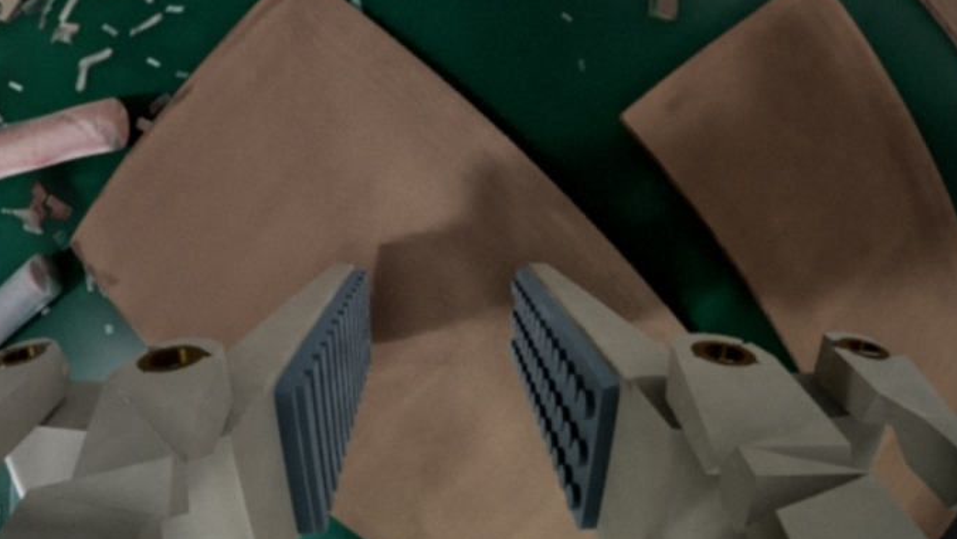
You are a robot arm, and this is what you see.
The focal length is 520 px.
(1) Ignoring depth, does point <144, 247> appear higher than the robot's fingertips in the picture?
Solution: Yes
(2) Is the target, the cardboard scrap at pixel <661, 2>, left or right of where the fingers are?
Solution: Right
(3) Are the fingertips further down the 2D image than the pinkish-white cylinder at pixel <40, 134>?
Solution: Yes
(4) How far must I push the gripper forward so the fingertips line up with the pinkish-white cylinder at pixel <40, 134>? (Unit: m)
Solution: 0.015 m
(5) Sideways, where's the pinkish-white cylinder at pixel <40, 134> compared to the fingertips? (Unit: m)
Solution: Left by 0.103 m
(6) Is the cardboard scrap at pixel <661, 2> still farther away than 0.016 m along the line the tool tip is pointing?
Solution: Yes
